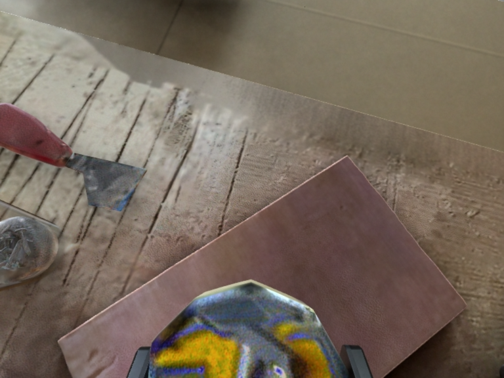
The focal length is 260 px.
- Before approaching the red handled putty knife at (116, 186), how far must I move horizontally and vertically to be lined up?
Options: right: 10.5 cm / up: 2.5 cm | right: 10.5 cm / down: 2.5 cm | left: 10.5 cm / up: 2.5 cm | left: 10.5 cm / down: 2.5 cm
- left: 10.5 cm / up: 2.5 cm
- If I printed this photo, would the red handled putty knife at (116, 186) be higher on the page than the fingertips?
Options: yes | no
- yes
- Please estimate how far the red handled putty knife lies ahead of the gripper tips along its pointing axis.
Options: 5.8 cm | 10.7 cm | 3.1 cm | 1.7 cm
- 10.7 cm
